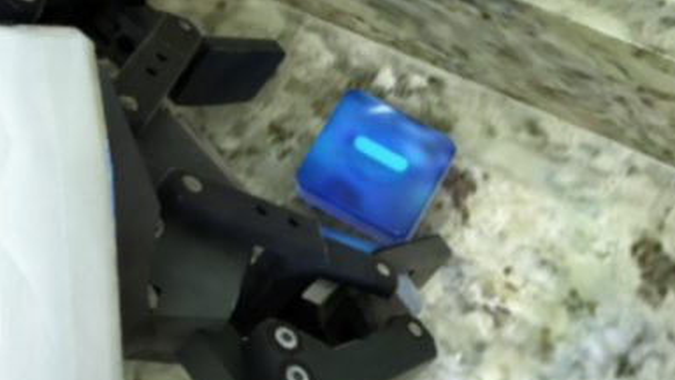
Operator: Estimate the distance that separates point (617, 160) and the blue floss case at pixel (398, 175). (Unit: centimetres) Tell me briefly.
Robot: Around 7.9 cm, point to point.
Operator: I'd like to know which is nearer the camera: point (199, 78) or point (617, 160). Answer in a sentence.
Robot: Point (199, 78) is closest.
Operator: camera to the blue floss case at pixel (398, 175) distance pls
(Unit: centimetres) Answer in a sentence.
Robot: Its depth is about 33.9 cm.
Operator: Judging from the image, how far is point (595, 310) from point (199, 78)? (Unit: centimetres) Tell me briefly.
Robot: About 14.9 cm, straight-line.
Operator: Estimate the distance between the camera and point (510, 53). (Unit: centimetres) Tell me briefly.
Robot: Estimated at 32.8 cm.
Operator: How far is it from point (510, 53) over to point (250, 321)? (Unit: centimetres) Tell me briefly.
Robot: About 12.7 cm apart.
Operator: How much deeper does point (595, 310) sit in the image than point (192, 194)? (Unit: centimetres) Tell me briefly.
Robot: Around 11.5 cm, I think.
